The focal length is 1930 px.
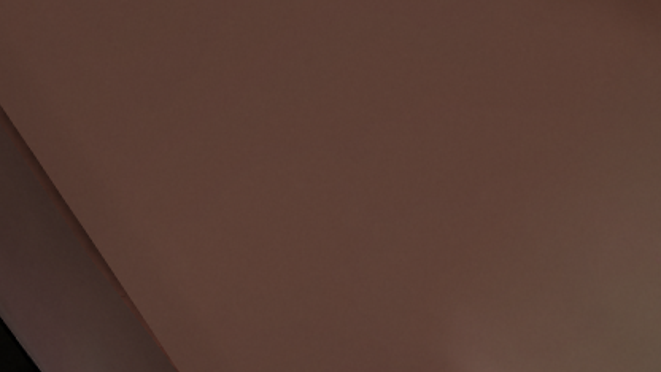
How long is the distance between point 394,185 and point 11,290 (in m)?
0.08

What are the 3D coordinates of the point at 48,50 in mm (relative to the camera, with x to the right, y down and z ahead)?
(-45, -22, 311)

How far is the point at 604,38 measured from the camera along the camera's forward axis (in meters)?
0.32

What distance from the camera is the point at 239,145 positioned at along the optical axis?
30.8 centimetres

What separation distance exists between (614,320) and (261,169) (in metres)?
0.06

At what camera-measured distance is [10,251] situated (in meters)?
0.33

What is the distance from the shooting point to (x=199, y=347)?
30.1 cm

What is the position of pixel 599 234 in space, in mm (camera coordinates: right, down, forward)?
(43, 8, 307)

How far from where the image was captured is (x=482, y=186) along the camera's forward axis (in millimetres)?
307

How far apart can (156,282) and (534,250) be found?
6.0cm

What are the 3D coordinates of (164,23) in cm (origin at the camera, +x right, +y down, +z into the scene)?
(-2.7, -2.6, 31.3)

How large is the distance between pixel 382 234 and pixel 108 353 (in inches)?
1.93

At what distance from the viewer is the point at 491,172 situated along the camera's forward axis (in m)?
0.31

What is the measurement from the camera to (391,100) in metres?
0.31

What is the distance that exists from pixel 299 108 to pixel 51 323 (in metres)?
0.06

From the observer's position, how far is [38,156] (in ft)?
1.01

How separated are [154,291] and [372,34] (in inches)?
2.15

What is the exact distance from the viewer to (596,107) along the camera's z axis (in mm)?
311
